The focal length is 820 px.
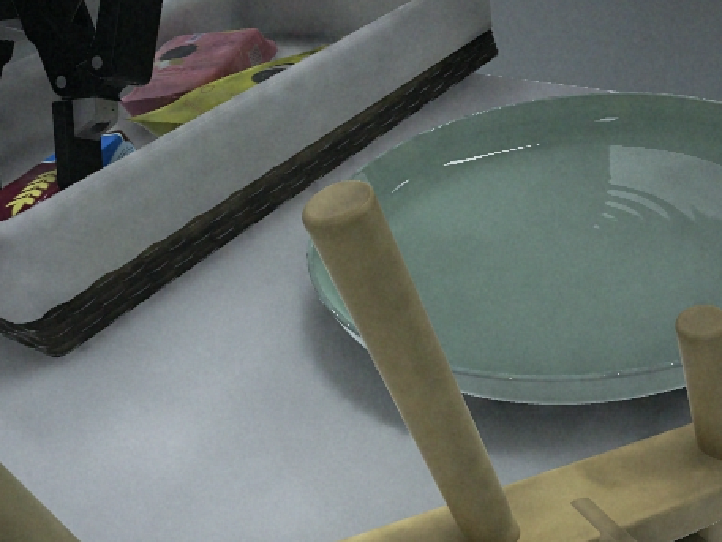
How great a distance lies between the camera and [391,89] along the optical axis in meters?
0.406

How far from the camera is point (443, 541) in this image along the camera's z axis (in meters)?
0.133

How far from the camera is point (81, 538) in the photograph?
225 mm

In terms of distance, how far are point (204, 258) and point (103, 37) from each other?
0.322 feet

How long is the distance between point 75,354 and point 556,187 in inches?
7.47

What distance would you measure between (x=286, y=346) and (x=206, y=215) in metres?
0.086

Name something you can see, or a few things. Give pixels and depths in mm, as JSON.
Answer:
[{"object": "wooden plate rack", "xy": [610, 515], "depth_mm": 140}]

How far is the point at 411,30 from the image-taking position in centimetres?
40.5

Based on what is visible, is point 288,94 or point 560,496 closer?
point 560,496

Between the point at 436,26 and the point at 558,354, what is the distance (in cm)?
23.9

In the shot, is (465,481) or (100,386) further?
(100,386)

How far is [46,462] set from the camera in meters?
0.255

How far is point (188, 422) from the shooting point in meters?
0.255

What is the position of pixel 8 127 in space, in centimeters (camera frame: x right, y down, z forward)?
(-19.1, -7.8, 46.3)

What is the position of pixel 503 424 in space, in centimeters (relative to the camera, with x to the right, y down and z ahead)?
(3.9, 4.2, 22.4)

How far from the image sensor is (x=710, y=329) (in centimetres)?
13.8

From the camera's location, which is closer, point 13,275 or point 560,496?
point 560,496

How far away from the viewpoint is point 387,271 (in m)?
0.099
